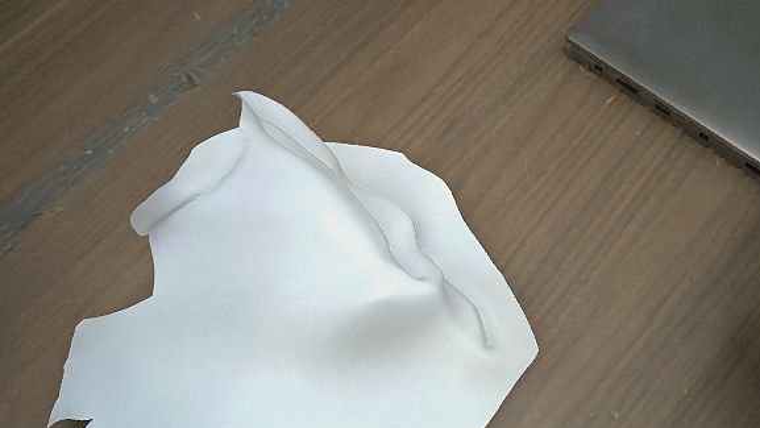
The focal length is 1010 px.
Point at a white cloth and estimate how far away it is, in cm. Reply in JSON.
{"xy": [345, 365], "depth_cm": 42.1}
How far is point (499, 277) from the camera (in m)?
0.469
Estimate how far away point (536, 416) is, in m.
0.444
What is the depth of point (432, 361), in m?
0.430
